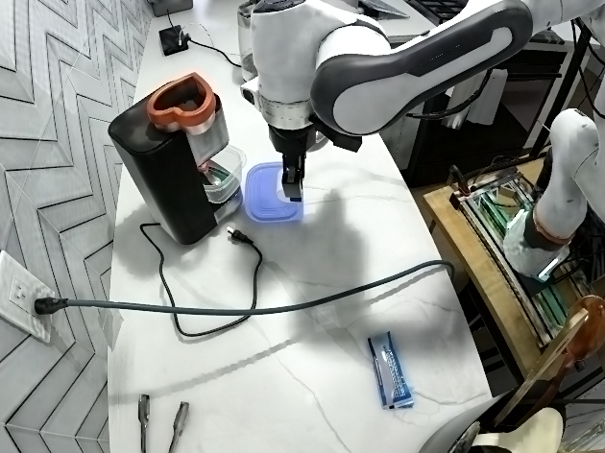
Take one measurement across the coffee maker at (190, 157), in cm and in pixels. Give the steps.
Actual span ~ 18.1 cm
Endpoints: (137, 187), (229, 136)
Span in pixels = sqrt((229 - 137)**2 + (187 - 136)**2) = 105 px
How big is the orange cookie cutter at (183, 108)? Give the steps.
Actual span ~ 9.5 cm
Endpoints: (154, 123), (214, 94)
Span in pixels = sqrt((214 - 154)**2 + (123 - 94)**2) = 67 px
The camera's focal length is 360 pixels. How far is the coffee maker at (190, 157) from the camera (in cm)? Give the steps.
Depth = focal length * actual span / span in pixels = 360 * 18.1 / 105 = 62.1 cm
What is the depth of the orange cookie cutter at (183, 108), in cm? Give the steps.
Depth = focal length * actual span / span in pixels = 360 * 9.5 / 67 = 51.0 cm
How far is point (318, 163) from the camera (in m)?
0.778
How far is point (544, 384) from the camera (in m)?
0.335
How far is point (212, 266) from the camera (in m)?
0.661
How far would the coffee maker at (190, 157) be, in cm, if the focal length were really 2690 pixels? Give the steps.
Depth = focal length * actual span / span in pixels = 2690 * 18.1 / 105 = 463.7 cm
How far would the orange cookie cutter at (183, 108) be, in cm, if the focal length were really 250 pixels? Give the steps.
Depth = focal length * actual span / span in pixels = 250 * 9.5 / 67 = 35.4 cm
